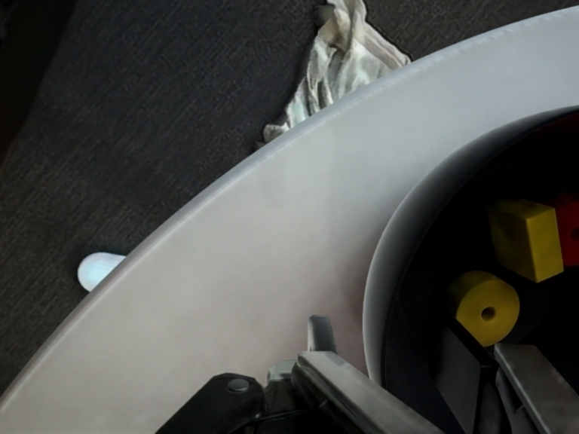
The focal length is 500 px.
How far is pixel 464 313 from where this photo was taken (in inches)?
9.38

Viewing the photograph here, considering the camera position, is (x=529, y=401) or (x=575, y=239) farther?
(x=575, y=239)

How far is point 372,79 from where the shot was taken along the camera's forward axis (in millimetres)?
974

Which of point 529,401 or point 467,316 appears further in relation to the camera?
point 467,316

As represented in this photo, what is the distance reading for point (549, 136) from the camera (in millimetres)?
220

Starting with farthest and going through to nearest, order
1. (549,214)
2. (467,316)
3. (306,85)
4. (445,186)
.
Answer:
(306,85) > (467,316) > (549,214) > (445,186)

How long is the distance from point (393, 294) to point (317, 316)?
28mm

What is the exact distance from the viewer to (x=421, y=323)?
9.89 inches

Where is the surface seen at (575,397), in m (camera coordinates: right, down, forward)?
(0.055, 0.035, 0.097)

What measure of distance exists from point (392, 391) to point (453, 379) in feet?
0.27

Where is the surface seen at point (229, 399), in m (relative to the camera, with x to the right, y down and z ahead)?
(-0.013, 0.040, 0.109)

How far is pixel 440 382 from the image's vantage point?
158 mm

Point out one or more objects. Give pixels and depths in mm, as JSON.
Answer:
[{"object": "yellow block", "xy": [530, 234], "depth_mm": 219}]

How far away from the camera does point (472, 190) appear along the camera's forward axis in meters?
0.24

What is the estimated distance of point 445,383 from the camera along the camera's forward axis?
0.505ft

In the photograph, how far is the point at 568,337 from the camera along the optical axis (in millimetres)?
267

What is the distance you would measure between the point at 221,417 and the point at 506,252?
0.18m
